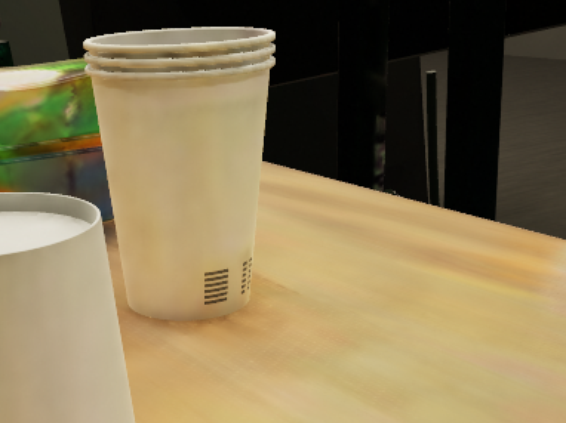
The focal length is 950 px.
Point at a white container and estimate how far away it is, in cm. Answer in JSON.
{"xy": [191, 232], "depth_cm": 38.2}
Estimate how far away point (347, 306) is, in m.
0.408
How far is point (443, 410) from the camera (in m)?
0.315
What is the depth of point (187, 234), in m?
0.382
